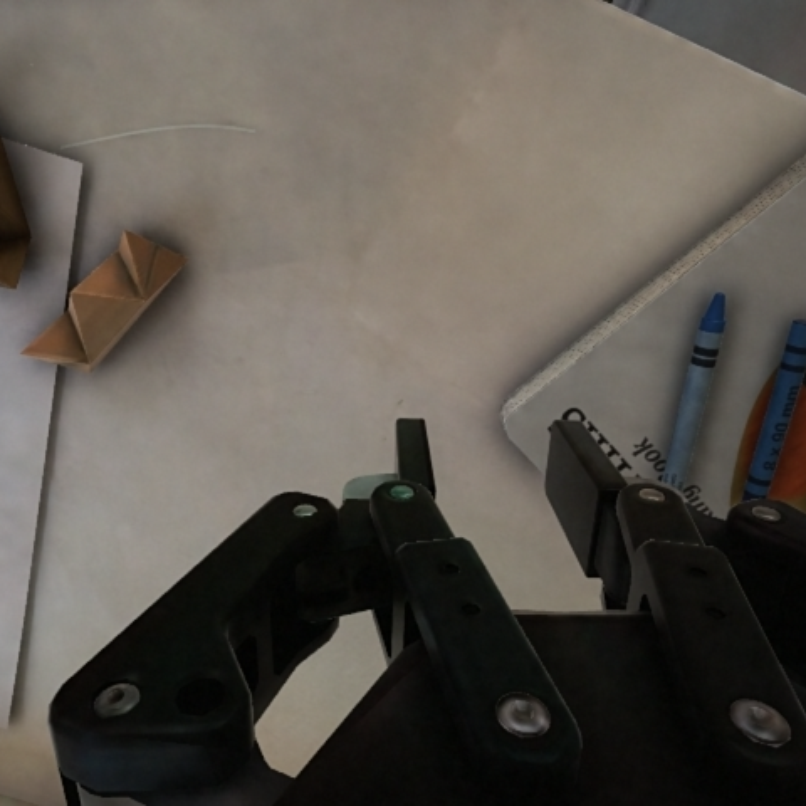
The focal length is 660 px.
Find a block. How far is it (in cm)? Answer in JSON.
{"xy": [146, 264], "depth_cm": 22.7}
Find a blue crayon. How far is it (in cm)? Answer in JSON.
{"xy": [706, 345], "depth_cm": 22.5}
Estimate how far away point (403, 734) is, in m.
0.077
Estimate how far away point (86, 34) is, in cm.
21.6
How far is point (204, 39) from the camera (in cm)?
21.6
